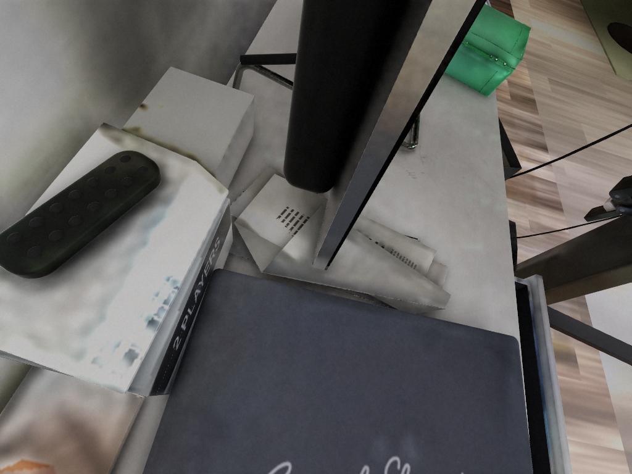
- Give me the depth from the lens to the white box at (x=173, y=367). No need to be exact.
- 22 centimetres
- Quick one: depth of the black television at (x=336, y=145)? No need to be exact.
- 25 centimetres
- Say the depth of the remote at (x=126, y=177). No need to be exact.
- 22 centimetres
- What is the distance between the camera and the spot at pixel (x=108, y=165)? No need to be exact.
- 22 centimetres
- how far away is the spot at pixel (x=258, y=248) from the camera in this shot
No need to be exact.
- 31 centimetres
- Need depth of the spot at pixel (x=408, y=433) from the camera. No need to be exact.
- 25 centimetres
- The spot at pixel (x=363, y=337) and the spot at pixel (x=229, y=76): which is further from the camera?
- The spot at pixel (x=229, y=76)
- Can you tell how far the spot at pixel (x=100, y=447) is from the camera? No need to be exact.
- 23 centimetres
